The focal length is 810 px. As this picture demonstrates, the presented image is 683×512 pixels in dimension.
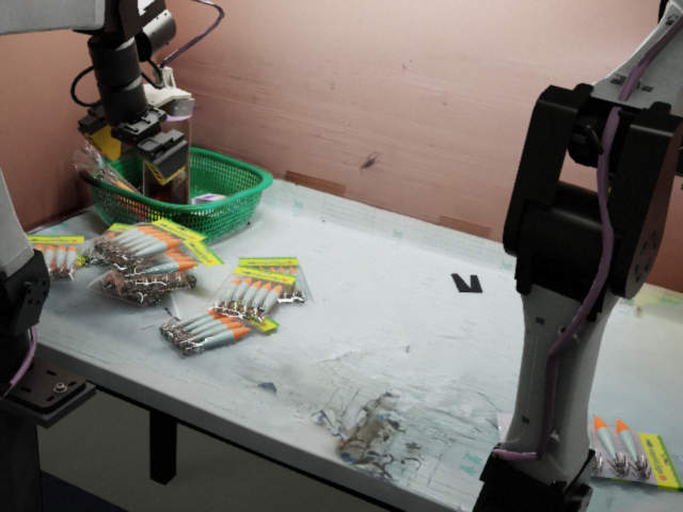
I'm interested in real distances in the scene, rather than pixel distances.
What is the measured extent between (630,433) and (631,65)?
56.5 cm

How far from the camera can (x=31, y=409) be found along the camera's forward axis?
35.83 inches

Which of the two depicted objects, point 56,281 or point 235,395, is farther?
point 56,281

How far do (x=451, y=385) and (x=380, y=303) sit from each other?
0.225m

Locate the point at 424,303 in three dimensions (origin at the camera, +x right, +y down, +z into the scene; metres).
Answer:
(0.130, 0.075, 1.268)

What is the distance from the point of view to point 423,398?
3.406 ft

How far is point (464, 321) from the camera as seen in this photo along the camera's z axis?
122.9 cm

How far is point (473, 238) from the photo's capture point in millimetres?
1389

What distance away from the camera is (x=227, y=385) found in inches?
40.20

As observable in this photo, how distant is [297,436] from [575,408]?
40.5 cm

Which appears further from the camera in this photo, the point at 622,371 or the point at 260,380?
the point at 622,371

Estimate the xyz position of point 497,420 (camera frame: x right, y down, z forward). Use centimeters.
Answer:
(19.3, 20.4, 99.7)

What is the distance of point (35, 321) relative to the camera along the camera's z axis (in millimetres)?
932

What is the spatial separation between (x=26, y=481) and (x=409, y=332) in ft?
1.816

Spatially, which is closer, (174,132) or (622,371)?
(174,132)

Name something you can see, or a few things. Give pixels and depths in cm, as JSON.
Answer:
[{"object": "green plastic basket", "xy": [258, 173], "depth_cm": 147.3}, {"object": "bagged jig pack", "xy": [145, 238], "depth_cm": 116.6}]

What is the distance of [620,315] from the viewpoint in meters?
1.298

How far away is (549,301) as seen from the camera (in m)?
0.573
